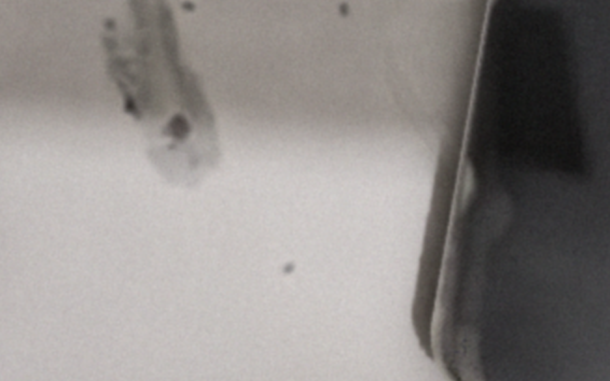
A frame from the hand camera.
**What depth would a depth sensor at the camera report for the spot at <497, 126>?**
11.1 cm

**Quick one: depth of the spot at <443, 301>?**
11.4 cm

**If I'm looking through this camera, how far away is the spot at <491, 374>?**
11.1 cm

